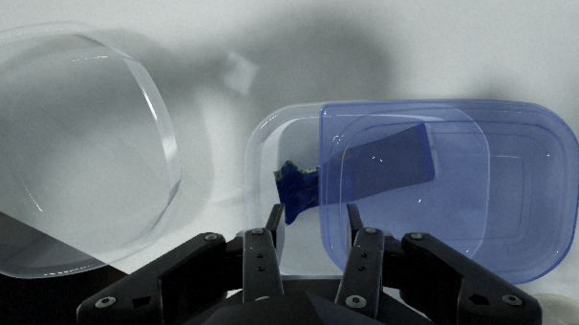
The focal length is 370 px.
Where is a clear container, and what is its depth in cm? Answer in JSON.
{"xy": [62, 163], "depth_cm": 29.5}
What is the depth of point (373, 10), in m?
0.283
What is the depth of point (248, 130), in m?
0.295
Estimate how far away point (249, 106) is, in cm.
29.2
